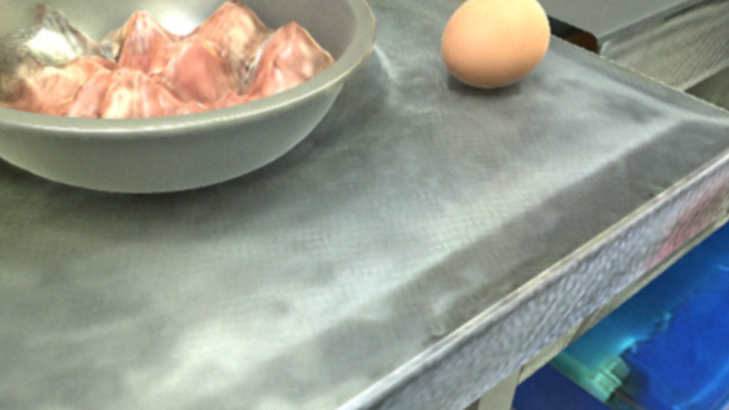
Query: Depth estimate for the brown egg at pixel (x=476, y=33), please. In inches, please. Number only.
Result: 13.6
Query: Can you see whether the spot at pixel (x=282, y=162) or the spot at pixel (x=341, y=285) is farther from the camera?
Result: spot at pixel (x=282, y=162)
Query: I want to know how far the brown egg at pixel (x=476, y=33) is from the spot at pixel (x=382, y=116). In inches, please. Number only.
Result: 2.1
